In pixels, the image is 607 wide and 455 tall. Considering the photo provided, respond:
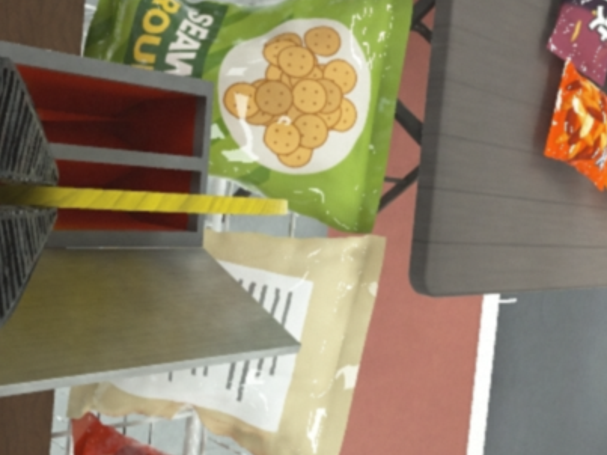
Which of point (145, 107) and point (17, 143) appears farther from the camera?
point (145, 107)

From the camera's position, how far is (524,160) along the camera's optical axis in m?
1.260

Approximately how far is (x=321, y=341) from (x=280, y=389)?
3.9cm

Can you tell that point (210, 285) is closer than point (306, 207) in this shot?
Yes

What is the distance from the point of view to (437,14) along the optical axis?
1094 millimetres

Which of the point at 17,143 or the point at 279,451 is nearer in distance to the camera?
the point at 17,143

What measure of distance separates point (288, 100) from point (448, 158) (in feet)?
2.224

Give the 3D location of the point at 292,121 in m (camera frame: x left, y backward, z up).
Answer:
(0.007, -0.469, 0.068)

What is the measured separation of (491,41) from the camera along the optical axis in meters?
1.153

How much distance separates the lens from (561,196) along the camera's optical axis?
136.4cm

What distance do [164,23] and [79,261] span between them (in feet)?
0.783

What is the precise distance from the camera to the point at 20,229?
16.8 cm

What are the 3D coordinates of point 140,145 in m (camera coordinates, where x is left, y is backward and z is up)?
(0.082, -0.368, 0.041)

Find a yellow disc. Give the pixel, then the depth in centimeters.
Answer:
(232, 202), 20.8 centimeters

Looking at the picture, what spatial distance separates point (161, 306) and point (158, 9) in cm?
26.8

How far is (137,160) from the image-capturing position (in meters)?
0.309

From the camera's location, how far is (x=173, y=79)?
31.8cm

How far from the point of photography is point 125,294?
275 mm
